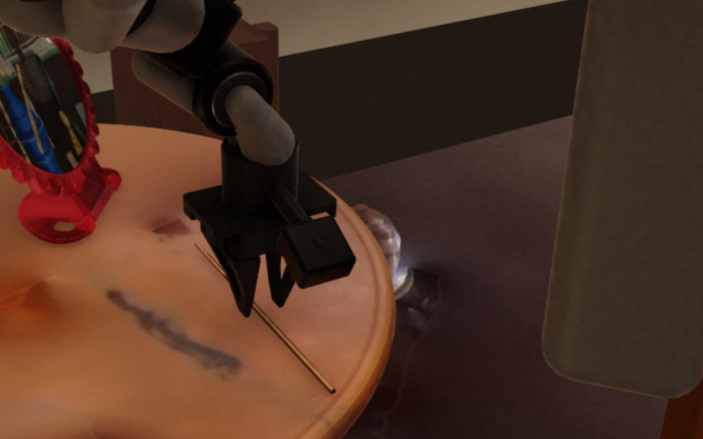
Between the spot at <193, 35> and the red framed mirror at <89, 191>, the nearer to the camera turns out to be the spot at <193, 35>.
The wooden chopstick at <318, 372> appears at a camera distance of 0.825 meters.
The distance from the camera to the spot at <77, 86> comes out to 1.062 meters.
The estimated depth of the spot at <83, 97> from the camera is 1.062 meters.
